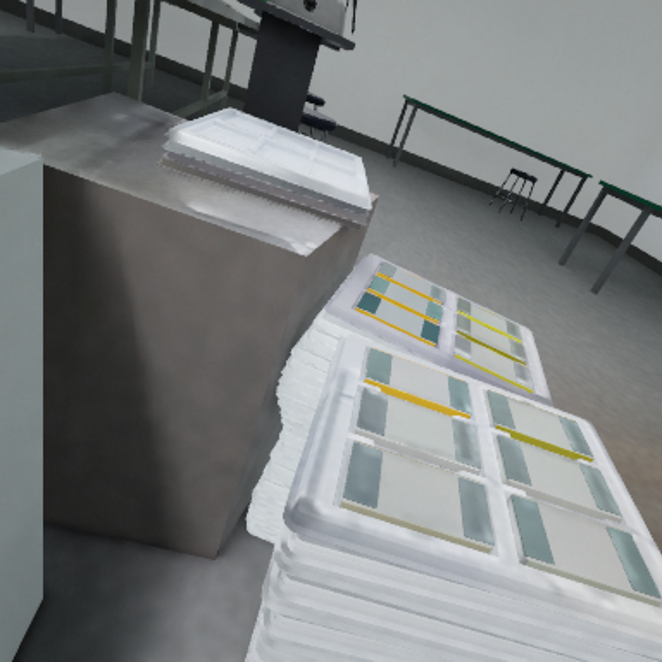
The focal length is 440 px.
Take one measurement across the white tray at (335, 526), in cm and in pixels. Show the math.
Actual size ~ 32.8 cm
Edges: (309, 429), (653, 540)
Apparent size = sqrt((653 - 309)**2 + (540 - 429)**2) = 361 px
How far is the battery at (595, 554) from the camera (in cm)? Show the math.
Actual size ~ 12.2 cm
Edges: (512, 526), (649, 572)
Apparent size = sqrt((649 - 512)**2 + (572 - 526)**2) = 145 px
Depth = focal length * actual size / apparent size = 440 * 12.2 / 145 = 37.0 cm
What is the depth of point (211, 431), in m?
0.579
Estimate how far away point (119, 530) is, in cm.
67.4
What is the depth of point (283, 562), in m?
0.304
